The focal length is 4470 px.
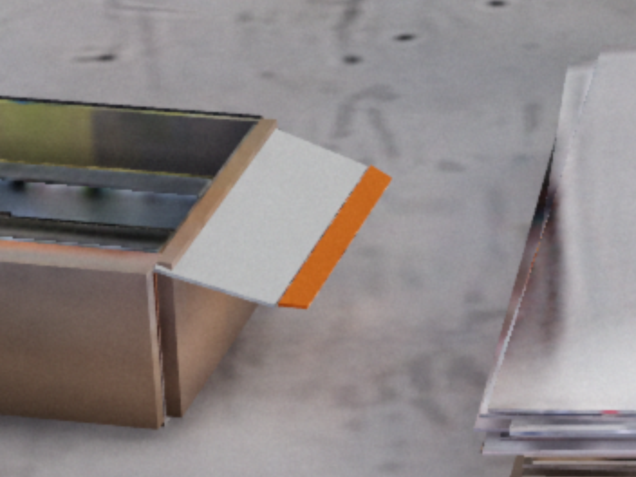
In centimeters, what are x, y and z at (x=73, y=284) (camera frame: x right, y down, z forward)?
(-2.9, 0.5, 52.3)

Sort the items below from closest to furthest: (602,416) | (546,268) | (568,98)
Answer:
(602,416), (546,268), (568,98)

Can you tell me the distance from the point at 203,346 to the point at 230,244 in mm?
14

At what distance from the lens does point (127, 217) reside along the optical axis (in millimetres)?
552

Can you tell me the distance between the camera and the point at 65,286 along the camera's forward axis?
524 millimetres

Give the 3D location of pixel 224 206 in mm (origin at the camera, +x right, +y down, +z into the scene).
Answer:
(-11, -4, 539)

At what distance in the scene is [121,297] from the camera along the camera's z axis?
1.713 ft

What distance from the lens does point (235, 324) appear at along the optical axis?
54.9 centimetres

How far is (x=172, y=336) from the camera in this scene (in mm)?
527

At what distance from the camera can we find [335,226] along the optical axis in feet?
1.78

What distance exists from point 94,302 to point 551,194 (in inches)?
2.54

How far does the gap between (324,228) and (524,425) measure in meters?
0.05

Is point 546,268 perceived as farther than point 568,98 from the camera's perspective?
No

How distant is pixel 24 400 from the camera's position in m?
0.53

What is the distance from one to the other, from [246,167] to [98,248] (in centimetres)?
2.9

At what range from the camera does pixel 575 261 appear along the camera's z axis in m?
0.53

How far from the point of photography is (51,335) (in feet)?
1.73

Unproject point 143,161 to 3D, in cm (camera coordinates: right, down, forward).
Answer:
(-2.2, -1.0, 56.6)

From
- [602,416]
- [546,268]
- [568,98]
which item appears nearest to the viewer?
[602,416]

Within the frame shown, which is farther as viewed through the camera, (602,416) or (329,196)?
(329,196)

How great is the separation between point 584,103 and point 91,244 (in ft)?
0.24
